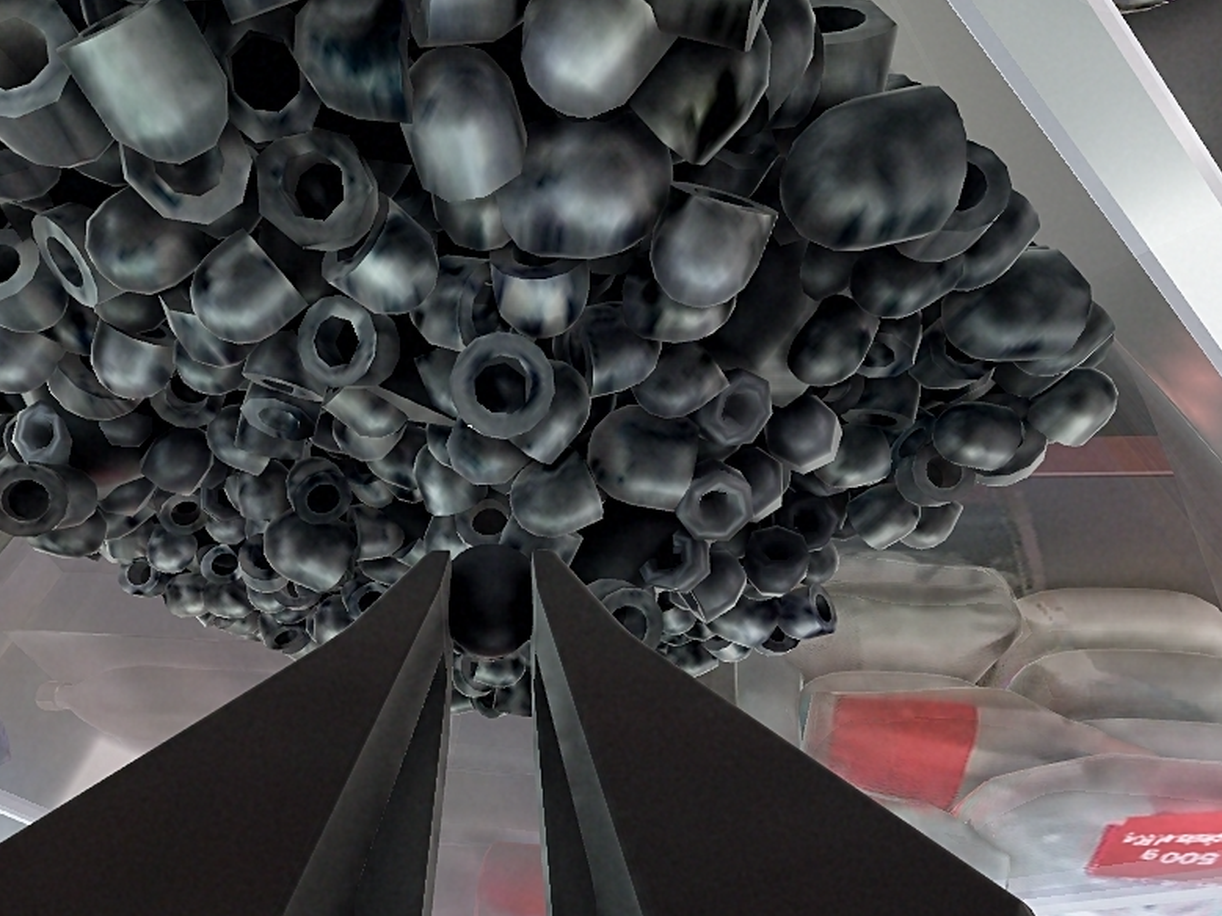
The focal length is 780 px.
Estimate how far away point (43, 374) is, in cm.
13.4
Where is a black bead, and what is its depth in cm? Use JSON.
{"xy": [480, 615], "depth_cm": 10.2}
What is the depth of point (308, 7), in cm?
7.6
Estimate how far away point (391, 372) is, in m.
0.121
